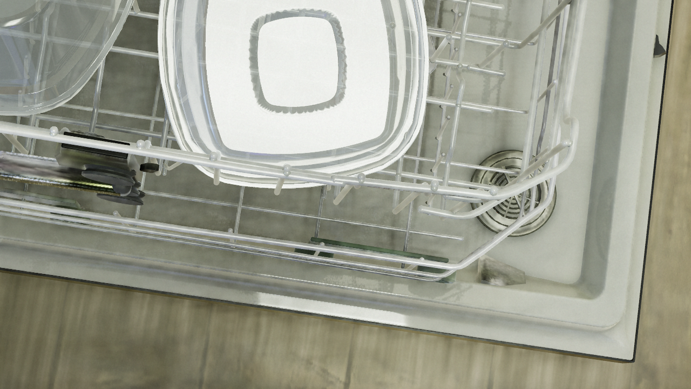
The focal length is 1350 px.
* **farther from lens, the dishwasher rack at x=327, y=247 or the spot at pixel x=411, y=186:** The dishwasher rack at x=327, y=247.
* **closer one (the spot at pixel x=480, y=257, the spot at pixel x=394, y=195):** The spot at pixel x=394, y=195.
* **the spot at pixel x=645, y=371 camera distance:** 1.46 meters.
